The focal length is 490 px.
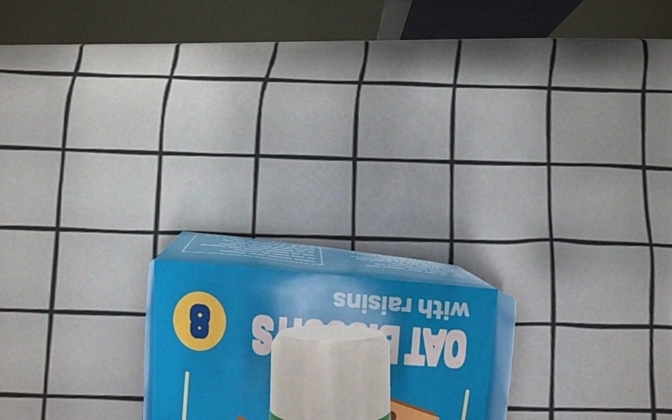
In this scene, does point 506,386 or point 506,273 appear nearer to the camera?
point 506,386

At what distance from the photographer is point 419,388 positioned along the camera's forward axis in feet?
0.600

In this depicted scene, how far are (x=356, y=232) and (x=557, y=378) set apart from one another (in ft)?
0.382

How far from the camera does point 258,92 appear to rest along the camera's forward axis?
24.1 cm

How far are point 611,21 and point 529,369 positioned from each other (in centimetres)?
101.3

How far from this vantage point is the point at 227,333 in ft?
0.604

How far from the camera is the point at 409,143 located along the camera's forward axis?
0.239 metres

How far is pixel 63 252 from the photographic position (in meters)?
0.232

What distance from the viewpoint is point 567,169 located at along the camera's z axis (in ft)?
0.785

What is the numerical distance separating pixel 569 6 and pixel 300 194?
0.327 meters

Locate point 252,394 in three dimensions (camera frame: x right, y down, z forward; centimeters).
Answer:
(-3.1, 6.9, 18.2)

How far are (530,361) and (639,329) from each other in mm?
55

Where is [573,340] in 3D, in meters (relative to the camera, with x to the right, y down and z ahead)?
(0.112, 0.062, 0.231)

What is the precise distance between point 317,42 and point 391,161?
2.80 inches

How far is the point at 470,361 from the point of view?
0.185 meters

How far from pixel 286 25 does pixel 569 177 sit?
856mm

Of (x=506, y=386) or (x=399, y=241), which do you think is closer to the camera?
(x=506, y=386)

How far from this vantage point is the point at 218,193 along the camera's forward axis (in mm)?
235

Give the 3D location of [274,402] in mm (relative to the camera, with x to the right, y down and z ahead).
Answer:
(-16, 50, 127)

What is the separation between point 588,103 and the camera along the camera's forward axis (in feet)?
0.796

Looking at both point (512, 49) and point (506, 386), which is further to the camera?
point (512, 49)
